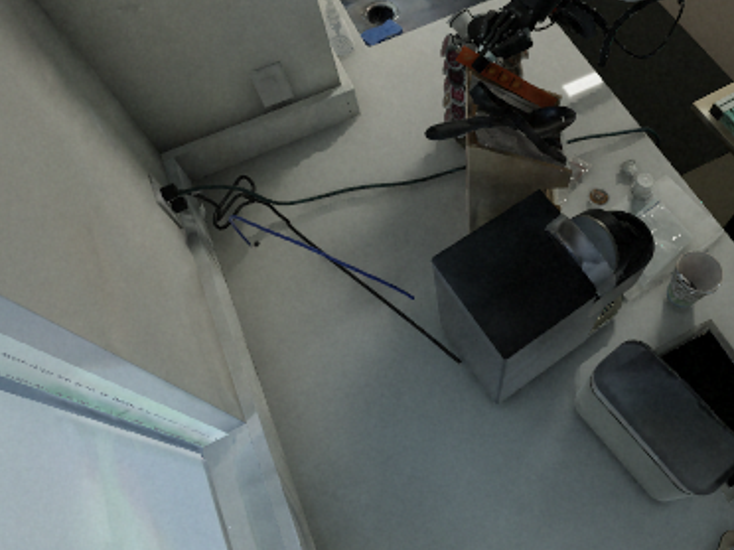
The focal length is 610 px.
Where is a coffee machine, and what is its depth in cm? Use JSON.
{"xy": [557, 282], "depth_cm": 94.6}
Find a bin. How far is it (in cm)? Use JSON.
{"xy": [658, 440], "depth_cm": 93.5}
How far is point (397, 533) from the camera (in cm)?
107.6
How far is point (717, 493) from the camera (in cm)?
109.4
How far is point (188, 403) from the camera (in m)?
0.881
